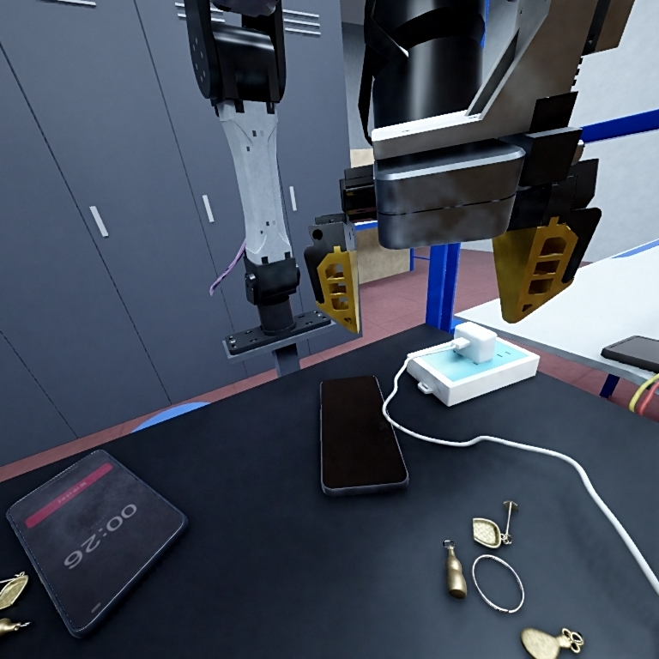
How far off is the white charging cable at pixel (622, 534) from whoever took this picture?
A. 30.4 cm
B. 121.5 cm
C. 60.7 cm
D. 15.2 cm
Answer:
D
Guess how far the gold teardrop-shaped charm at pixel (535, 643) is from the lens.
A. 14.2 cm
B. 31.4 cm
C. 21.1 cm
Answer:
A
Does the dark rectangular slab at pixel (643, 353) lie beyond 10 cm of the camera?
A. No
B. Yes
Answer:
B
Hey, which is nearer the camera, the point at (89, 116) or the brass dustpan charm at pixel (492, 536)?
A. the brass dustpan charm at pixel (492, 536)
B. the point at (89, 116)
Answer:
A
Give me the direct distance from the black phone at pixel (109, 537) to the white charging cable at pixel (622, 534).
A. 165.4 cm
B. 360.9 cm
C. 75.8 cm
D. 34.7 cm
Answer:
D
Which one is deeper in the image, the black phone at pixel (109, 537) or the point at (547, 231)?
A. the black phone at pixel (109, 537)
B. the point at (547, 231)
Answer:
A
Q: distance between the gold teardrop-shaped charm at pixel (535, 643) and the brass dustpan charm at pixel (492, 536)?
A. 13.1 cm
B. 8.2 cm
C. 5.1 cm
Answer:
C
